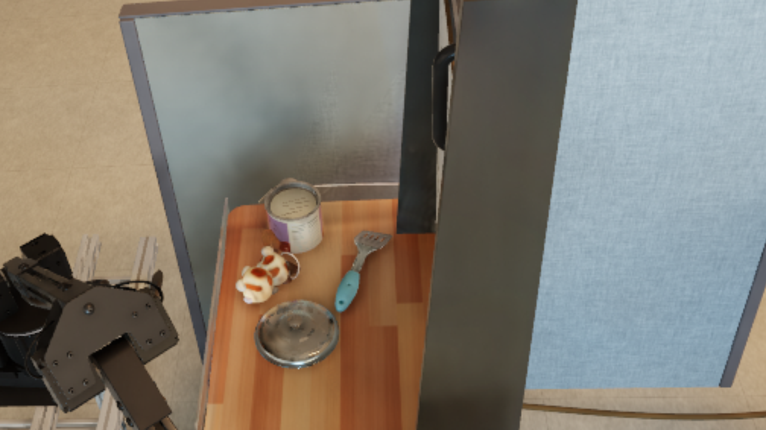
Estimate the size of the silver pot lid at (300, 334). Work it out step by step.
Real size ≈ 9.0 cm
Edge pixels: (253, 334), (338, 334)
Size in pixels = 338 - 253 = 85 px
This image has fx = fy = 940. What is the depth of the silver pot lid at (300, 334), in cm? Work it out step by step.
Distance from the camera = focal length · real size / size in pixels = 940 · 9.0 / 85 = 99.5 cm
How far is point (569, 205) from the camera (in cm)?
126.3
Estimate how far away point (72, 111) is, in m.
2.208
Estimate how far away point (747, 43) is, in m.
1.082
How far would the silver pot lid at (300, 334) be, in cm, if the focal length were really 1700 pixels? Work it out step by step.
Distance from the camera = focal length · real size / size in pixels = 1700 · 9.0 / 85 = 180.0 cm
